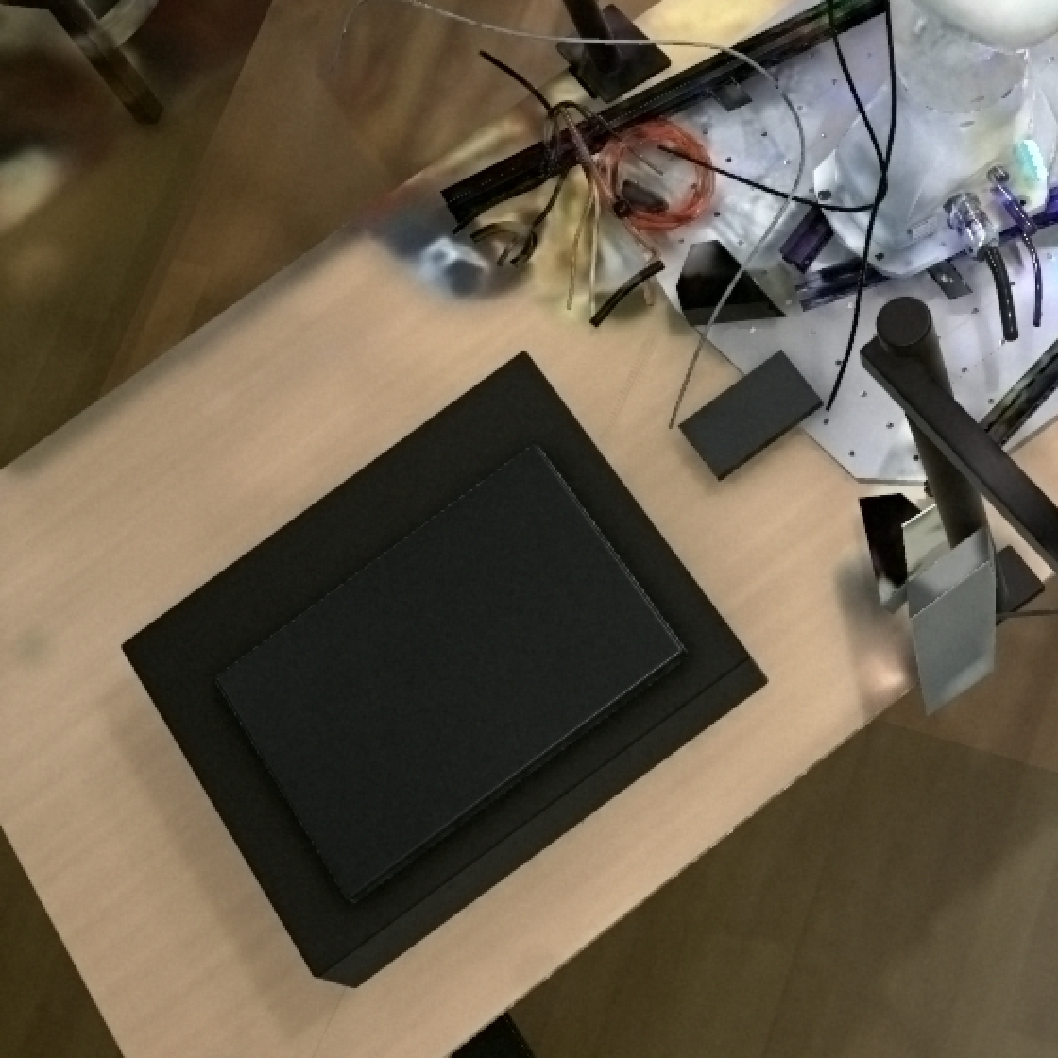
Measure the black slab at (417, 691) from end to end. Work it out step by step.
Physical span ≈ 34.0 cm
Edges: (281, 792), (612, 549)
Span in pixels = √((612 - 281)² + (792 - 549)²) = 411 px
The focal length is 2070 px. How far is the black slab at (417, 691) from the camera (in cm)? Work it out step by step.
Depth = focal length × physical span / span in pixels = 2070 × 34.0 / 411 = 171.2 cm
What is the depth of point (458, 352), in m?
1.94
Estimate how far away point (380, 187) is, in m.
2.87
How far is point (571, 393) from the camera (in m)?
1.90
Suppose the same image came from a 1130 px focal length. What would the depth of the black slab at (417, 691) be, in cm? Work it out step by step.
Depth = focal length × physical span / span in pixels = 1130 × 34.0 / 411 = 93.5 cm
